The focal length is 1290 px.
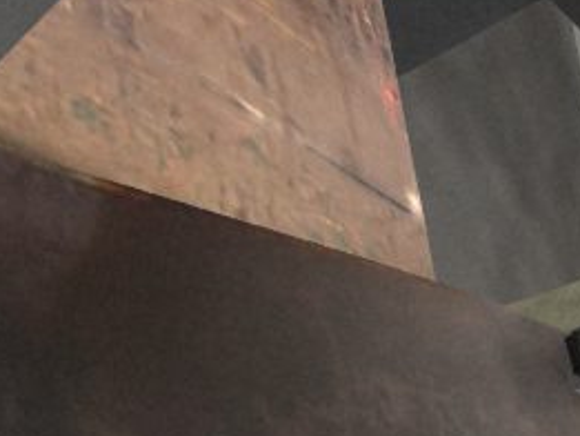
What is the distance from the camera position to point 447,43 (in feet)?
2.312

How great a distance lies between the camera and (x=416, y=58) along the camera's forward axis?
713 mm

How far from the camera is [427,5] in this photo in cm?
67.5

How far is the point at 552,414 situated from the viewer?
17.10 inches

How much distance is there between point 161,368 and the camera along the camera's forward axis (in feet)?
0.816

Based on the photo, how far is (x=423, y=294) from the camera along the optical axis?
37.9cm

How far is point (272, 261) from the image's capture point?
306 millimetres

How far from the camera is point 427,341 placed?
368 millimetres

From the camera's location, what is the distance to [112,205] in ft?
0.842
